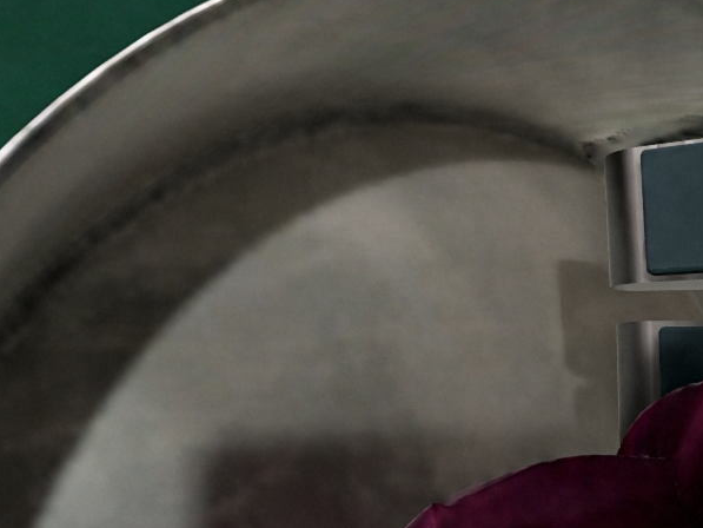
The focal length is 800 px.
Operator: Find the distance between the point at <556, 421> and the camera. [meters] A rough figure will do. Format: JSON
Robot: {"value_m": 0.17}
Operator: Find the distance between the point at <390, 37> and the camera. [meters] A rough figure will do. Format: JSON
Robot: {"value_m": 0.15}
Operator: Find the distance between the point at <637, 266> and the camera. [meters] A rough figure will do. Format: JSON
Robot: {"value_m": 0.14}
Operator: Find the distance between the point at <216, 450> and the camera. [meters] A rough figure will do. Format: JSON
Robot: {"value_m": 0.14}
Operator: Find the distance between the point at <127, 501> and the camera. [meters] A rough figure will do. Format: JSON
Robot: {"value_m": 0.13}
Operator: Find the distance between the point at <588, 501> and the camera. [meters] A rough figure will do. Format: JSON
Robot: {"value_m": 0.11}
